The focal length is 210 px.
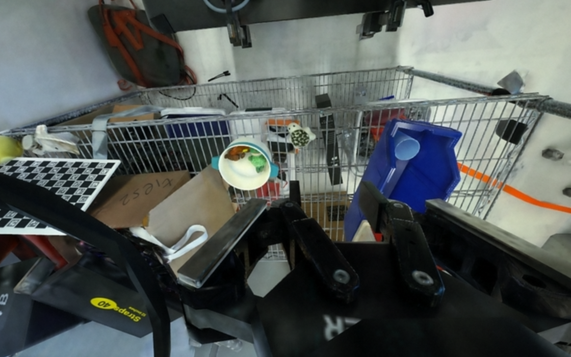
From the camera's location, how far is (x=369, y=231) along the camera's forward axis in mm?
455

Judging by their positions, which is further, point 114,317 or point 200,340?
point 114,317

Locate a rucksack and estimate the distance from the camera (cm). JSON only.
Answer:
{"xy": [122, 28], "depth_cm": 88.6}

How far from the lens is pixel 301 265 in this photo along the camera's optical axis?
8.5cm

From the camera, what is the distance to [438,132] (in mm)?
419

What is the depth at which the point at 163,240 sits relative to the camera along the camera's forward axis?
0.447 m

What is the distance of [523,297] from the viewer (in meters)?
0.073

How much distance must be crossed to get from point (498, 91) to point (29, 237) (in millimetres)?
1107

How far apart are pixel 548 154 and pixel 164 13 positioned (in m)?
1.938

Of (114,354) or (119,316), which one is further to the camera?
(114,354)

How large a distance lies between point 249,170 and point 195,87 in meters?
0.829

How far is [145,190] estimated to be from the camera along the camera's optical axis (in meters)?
0.520

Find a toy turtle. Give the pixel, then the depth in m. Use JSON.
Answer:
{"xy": [297, 138], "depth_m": 0.491}

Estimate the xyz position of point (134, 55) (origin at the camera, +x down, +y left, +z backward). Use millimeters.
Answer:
(-577, 708, -948)

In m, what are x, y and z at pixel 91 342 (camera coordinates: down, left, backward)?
(0.492, 0.585, -0.647)

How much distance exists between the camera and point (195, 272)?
0.239ft

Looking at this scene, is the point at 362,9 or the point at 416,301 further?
the point at 362,9

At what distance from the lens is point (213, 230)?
1.894 feet

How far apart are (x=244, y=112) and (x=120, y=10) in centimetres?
70.9
